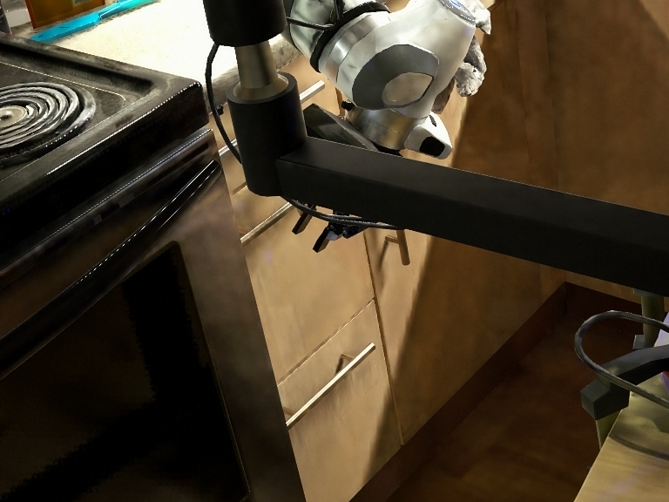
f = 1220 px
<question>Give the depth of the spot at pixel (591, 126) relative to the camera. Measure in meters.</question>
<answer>Relative to the camera, the spot at pixel (591, 126) sits at a depth of 2.0m.</answer>
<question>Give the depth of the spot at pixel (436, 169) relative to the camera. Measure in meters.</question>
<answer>Relative to the camera, the spot at pixel (436, 169) sits at a depth of 0.6m.</answer>
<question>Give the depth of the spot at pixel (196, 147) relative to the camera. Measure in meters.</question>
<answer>Relative to the camera, the spot at pixel (196, 147) sits at a depth of 1.2m.</answer>
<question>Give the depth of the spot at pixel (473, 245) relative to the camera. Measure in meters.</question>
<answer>Relative to the camera, the spot at pixel (473, 245) sits at a depth of 0.6m.</answer>
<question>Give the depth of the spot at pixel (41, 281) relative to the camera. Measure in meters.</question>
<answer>Relative to the camera, the spot at pixel (41, 281) sits at a depth of 1.1m.</answer>
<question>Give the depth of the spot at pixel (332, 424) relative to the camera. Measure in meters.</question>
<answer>Relative to the camera, the spot at pixel (332, 424) sits at a depth of 1.8m.</answer>
